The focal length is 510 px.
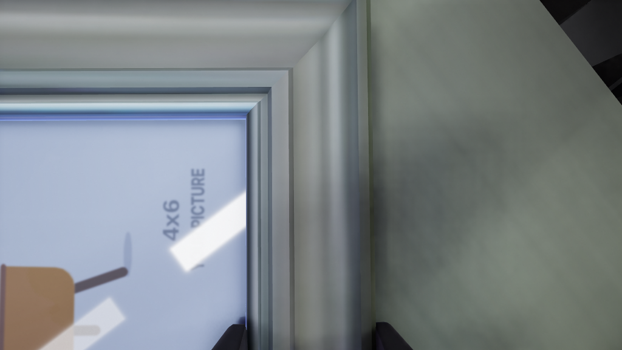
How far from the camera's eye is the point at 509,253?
136 millimetres

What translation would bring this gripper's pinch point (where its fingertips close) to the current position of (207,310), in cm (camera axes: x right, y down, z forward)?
(-2.2, -0.7, 0.3)

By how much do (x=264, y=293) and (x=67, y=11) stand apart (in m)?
0.071

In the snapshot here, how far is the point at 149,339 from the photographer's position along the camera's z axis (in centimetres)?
10.9

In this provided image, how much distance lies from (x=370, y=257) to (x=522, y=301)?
58mm

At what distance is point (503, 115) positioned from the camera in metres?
0.138

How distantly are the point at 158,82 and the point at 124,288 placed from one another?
0.044m

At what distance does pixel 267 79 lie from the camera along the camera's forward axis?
0.108 meters

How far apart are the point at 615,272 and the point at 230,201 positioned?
103 mm

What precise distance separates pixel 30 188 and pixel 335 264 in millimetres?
68

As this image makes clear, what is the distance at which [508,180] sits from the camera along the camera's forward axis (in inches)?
5.38

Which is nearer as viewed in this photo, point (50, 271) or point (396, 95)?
point (50, 271)

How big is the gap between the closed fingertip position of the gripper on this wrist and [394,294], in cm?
3.6

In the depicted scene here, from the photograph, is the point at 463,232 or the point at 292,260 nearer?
the point at 292,260

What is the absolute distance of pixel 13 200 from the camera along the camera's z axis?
0.110 m

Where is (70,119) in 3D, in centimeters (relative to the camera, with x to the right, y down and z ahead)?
(-5.2, -1.2, 11.1)

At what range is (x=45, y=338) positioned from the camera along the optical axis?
0.357 ft

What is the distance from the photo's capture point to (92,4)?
0.342 ft

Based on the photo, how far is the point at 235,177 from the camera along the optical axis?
11.2cm

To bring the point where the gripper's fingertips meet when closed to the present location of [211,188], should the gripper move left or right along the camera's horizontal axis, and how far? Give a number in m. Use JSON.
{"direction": "left", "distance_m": 0.021}

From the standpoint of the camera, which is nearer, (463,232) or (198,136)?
(198,136)

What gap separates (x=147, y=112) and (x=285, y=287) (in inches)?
1.84

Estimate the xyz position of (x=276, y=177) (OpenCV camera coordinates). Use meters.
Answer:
(-0.007, 0.001, 0.107)

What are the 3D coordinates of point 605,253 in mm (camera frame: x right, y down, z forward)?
(78, 21, 136)
